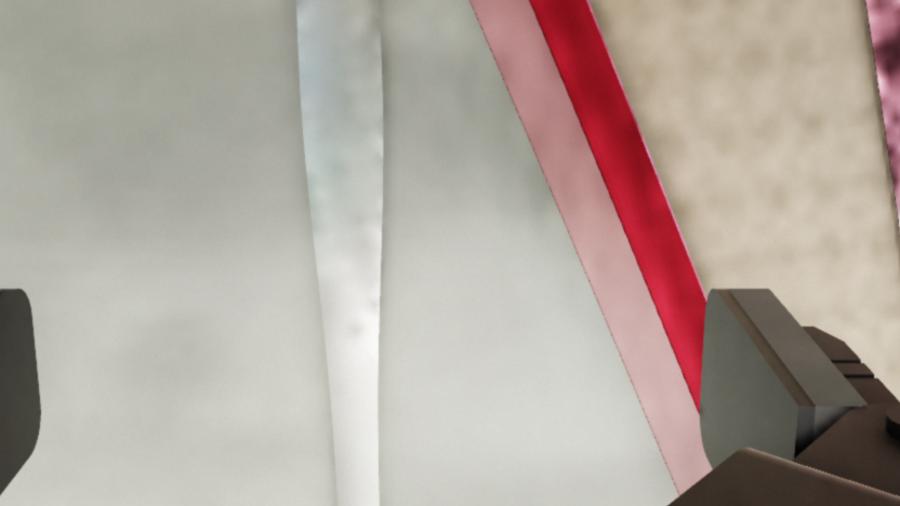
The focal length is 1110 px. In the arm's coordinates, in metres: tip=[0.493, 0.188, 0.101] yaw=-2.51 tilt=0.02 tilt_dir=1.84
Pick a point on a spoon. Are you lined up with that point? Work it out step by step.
Spoon: pixel (355, 158)
Spot straight below the gripper: (388, 252)
Offset right in the image: about -0.005 m
Offset up in the image: about 0.017 m
Image right, in the arm's axes = (cos(yaw), sin(yaw)) = (cos(-2.51), sin(-2.51)) = (-0.807, -0.590)
Image up, in the arm's axes = (-sin(yaw), cos(yaw)) = (0.590, -0.807)
Move = offset right * image right + offset up * image up = -0.005 * (-0.807, -0.590) + 0.017 * (0.590, -0.807) = (0.014, -0.011) m
Target = tip + move = (0.493, 0.188) + (0.014, -0.011) = (0.507, 0.177) m
Length of the move = sqrt(0.014^2 + (-0.011)^2) = 0.018 m
Lined up (within 0.02 m)? 0.018 < 0.02, so yes
